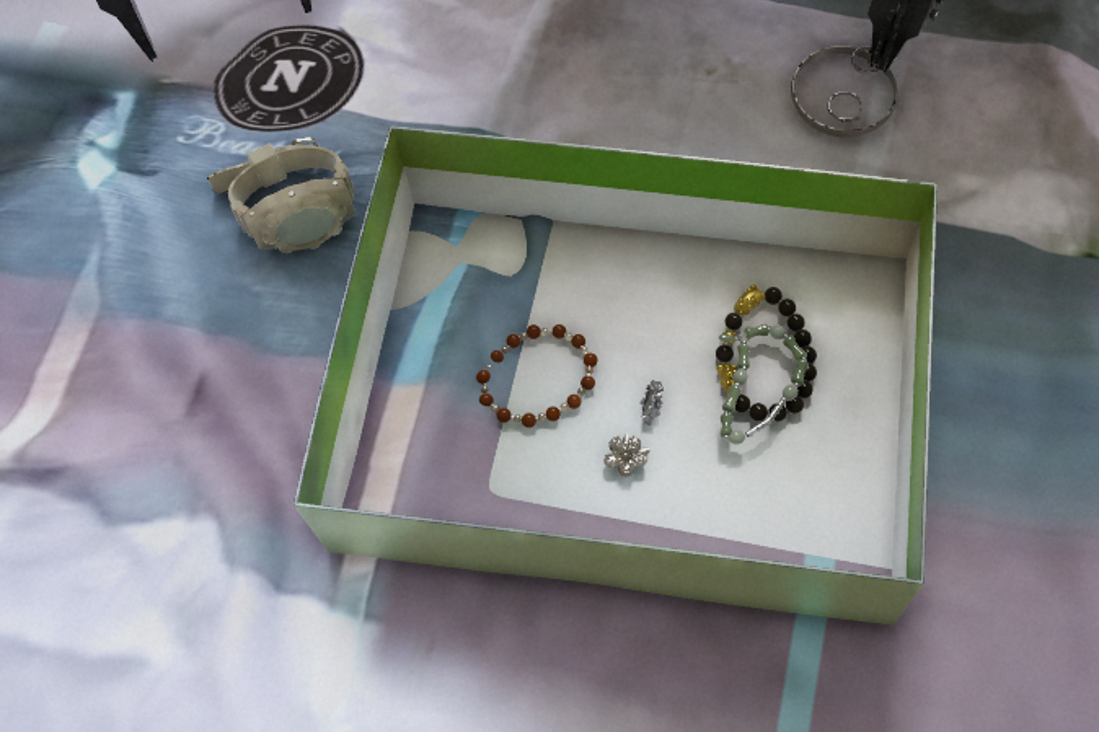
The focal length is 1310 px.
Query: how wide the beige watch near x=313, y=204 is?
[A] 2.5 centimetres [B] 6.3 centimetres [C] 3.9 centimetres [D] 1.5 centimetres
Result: [B]
